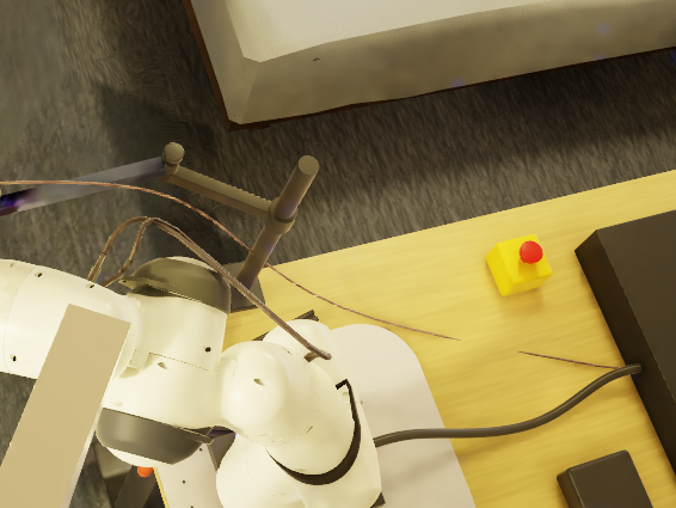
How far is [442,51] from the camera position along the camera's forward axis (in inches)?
111.18

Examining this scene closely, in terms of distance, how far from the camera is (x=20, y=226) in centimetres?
286.1

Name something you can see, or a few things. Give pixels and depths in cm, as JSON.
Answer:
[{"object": "stop button box", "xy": [517, 263], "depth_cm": 213.9}, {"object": "small black box", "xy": [618, 484], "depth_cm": 202.9}]

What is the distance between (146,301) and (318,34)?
4.807 feet

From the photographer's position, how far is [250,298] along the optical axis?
1.30 meters

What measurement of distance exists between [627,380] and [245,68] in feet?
3.36

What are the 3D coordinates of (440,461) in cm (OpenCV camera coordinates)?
(16.2, 32.9, 201.3)

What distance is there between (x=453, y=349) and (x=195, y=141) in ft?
3.89

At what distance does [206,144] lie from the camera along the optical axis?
307.6cm

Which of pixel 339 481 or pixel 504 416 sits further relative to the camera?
pixel 504 416

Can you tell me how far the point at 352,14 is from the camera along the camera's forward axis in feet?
8.79

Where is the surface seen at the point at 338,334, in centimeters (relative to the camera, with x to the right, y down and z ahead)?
(0.1, 13.0, 205.7)

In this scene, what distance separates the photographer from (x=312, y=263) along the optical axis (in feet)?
6.90

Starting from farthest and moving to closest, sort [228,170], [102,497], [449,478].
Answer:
1. [228,170]
2. [102,497]
3. [449,478]

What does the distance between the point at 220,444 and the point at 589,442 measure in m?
0.63

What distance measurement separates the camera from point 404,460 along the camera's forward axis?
78.65 inches

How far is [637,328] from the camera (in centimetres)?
212.5

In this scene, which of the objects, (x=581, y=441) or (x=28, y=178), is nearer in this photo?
(x=581, y=441)
